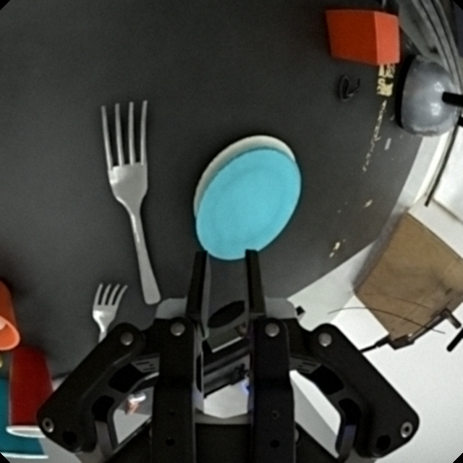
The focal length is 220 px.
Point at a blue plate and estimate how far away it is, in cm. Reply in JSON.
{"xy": [242, 194], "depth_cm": 16.7}
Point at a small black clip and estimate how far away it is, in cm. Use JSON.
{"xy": [340, 85], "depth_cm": 15.7}
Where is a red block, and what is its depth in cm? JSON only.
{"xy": [365, 37], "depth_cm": 9.5}
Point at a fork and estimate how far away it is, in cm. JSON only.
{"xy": [134, 186], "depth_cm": 12.8}
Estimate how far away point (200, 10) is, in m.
0.079
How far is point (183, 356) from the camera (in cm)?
6.2
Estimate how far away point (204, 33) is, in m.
0.091
